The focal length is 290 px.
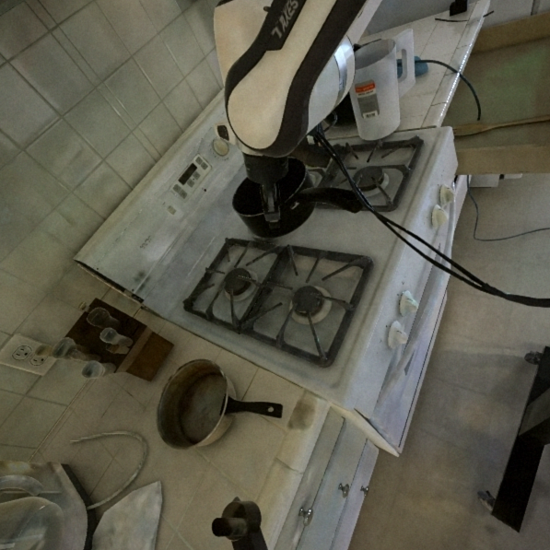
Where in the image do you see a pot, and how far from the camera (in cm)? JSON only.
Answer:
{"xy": [188, 403], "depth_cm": 60.6}

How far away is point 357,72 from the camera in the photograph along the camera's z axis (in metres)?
0.720

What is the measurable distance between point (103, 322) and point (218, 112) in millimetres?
683

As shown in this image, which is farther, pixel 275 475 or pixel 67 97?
pixel 67 97

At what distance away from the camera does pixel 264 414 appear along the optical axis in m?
0.476

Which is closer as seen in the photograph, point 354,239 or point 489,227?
point 354,239

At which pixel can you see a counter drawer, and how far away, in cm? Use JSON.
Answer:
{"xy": [319, 528], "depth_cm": 64.4}

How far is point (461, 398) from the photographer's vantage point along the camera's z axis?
1.176m

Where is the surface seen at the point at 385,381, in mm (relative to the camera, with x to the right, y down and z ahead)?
(243, 236, 627)

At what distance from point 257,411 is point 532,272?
151.6cm

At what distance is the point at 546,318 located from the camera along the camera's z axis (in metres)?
1.219

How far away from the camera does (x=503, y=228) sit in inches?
59.75

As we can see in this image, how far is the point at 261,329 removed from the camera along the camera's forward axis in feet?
2.246

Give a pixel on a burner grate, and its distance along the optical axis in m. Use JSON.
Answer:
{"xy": [415, 143], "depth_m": 0.771}

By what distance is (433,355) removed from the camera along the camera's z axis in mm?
1306

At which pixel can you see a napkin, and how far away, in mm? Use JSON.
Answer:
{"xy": [134, 526], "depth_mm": 498}

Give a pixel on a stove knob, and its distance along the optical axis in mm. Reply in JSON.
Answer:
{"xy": [406, 309], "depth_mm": 608}

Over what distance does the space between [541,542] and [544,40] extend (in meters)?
1.702

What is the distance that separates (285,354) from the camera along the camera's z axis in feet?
1.939

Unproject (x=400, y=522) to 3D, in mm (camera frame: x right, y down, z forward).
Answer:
(457, 906, 1036)

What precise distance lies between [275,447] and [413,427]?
957 millimetres

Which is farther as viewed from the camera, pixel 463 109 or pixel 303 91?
pixel 463 109
